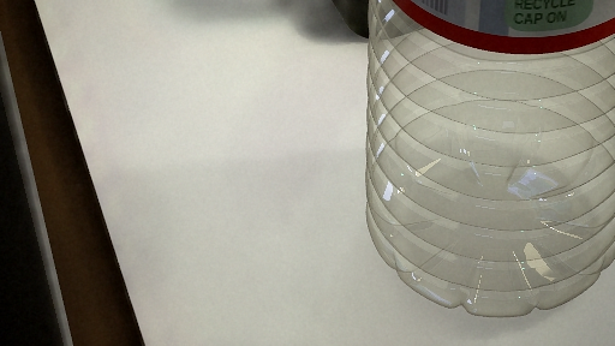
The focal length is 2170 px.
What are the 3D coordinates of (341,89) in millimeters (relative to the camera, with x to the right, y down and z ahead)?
(9, -22, 573)

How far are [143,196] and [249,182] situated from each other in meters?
0.03

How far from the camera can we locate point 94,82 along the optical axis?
57.5 cm

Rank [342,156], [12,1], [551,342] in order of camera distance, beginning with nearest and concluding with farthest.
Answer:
[551,342] → [342,156] → [12,1]

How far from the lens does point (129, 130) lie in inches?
22.20

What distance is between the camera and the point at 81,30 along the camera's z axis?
1.929ft

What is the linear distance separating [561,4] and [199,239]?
0.455 feet

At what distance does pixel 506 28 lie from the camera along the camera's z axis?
0.44m

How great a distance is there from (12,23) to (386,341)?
6.02 inches

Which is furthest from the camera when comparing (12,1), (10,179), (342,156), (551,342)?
(12,1)

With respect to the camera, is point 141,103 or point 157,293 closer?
point 157,293

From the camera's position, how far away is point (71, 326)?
531 mm

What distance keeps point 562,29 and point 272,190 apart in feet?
0.42

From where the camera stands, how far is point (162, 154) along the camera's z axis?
0.56m

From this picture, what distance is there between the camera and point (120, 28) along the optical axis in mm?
588

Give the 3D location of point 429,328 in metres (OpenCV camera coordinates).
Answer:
(0.029, 0.037, 0.521)

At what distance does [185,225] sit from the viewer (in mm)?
543

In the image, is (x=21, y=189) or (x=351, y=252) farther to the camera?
(x=351, y=252)

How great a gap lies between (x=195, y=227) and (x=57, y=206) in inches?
1.55

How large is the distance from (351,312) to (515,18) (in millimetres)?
112

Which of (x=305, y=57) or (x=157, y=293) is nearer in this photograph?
(x=157, y=293)

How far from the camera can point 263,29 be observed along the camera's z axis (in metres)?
0.59

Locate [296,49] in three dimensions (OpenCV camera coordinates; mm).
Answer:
(-3, -33, 582)
